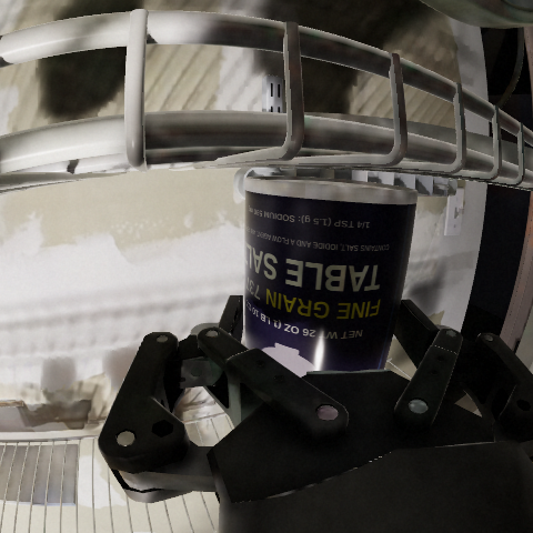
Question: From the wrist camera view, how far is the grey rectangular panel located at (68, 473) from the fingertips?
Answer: My estimate: 44.6 centimetres.

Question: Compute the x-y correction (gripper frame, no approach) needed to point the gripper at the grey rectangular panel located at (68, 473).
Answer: Shift 32.3 centimetres left and 30.7 centimetres down.

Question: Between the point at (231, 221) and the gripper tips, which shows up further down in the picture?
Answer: In the picture, the gripper tips appear further down.

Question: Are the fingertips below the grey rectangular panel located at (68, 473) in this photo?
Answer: No.

